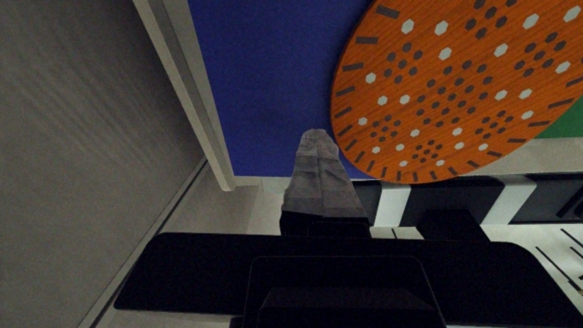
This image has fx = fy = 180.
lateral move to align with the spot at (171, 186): 8 inches left.
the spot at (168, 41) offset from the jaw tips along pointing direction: 6 inches.
